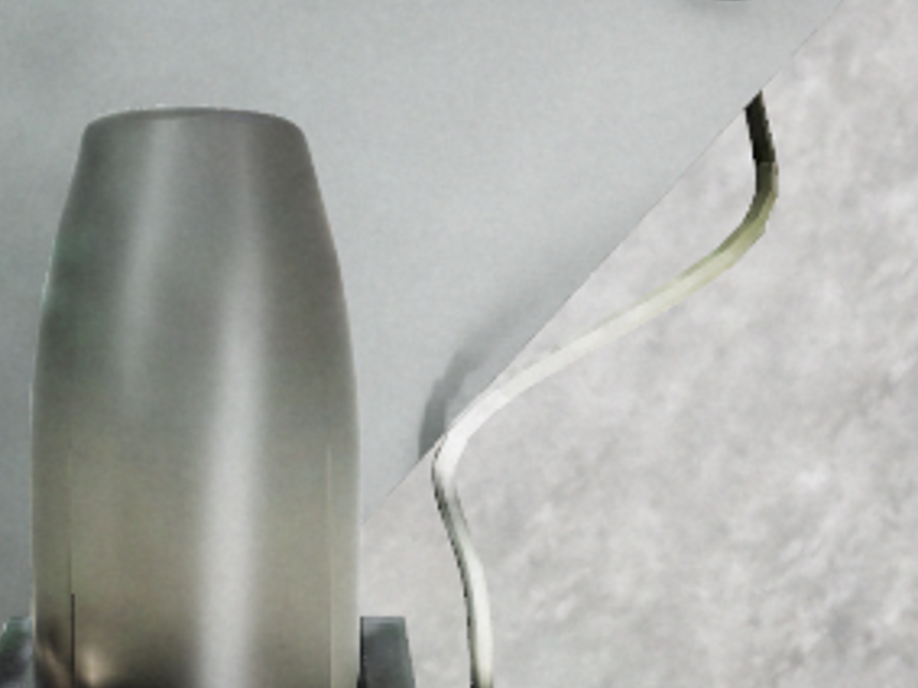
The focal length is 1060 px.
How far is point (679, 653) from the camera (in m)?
1.15
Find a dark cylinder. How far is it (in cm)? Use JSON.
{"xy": [196, 514], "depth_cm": 10.7}
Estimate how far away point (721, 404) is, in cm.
112.5
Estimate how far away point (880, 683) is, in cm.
118.0
